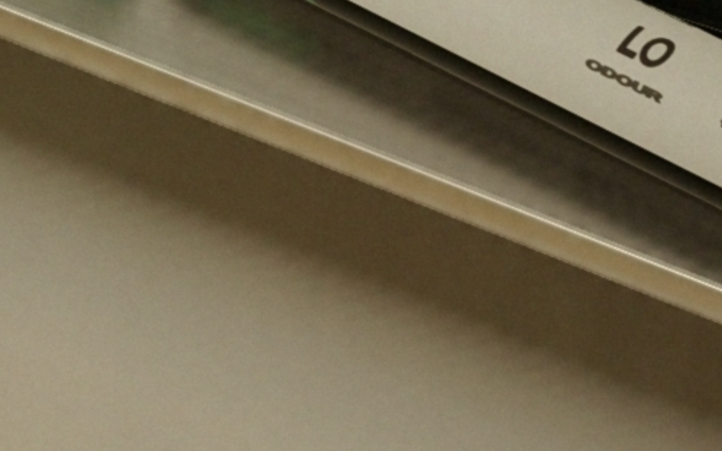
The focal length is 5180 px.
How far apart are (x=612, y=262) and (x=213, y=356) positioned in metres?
0.164

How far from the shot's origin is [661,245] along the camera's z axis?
18.69 inches

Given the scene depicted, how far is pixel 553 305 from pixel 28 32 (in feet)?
0.362

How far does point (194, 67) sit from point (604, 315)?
10.1 cm

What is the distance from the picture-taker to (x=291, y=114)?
0.492 metres

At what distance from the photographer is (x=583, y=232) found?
1.532 feet

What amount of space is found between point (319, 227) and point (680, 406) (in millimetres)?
50

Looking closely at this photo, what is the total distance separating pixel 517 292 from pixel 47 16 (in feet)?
0.338

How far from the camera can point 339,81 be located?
497mm

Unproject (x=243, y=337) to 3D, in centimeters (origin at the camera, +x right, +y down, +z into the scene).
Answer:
(-1.4, 1.3, 62.1)

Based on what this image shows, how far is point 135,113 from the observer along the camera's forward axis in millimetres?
615

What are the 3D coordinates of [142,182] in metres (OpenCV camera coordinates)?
(-0.026, -0.005, 0.619)

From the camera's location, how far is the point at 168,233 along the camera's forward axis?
620 mm

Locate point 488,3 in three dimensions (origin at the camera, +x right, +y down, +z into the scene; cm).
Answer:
(1.2, -2.1, 48.7)

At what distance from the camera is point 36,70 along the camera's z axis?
2.040 ft

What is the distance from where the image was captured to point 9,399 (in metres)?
0.649

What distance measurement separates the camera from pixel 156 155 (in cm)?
61.6
